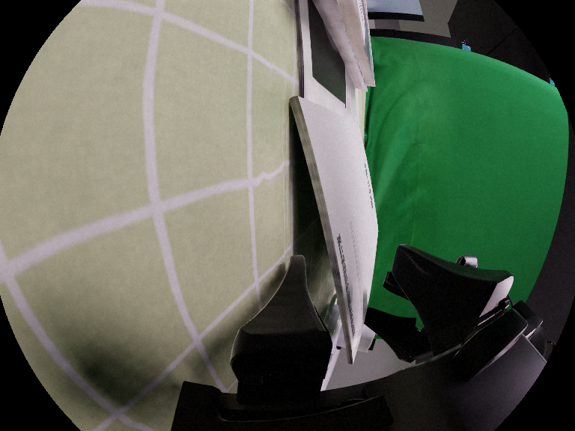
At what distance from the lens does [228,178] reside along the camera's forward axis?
6.4 cm

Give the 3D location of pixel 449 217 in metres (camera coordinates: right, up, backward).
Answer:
(0.454, -0.005, -0.451)

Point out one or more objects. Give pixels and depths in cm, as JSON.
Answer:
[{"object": "white book", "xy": [343, 45], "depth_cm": 14.5}]

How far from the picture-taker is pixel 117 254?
0.03 metres

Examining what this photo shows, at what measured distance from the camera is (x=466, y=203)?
41.7 cm

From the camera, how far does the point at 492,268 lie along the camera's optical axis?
1.329 ft

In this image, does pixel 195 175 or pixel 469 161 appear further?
pixel 469 161

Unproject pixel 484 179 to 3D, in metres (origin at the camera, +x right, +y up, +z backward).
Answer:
(0.541, 0.097, -0.373)

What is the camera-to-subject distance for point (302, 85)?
0.10 meters

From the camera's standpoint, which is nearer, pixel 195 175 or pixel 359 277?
pixel 195 175

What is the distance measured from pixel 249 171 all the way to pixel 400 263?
0.10 meters

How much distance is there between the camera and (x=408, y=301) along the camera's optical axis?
1.859ft

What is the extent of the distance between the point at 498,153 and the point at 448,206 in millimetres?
226

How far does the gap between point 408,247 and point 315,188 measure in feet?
0.21

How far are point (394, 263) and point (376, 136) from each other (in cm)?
47.1

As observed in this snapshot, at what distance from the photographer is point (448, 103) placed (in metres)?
0.36

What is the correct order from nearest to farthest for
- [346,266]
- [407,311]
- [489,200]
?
1. [346,266]
2. [489,200]
3. [407,311]

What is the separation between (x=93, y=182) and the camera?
0.03 m
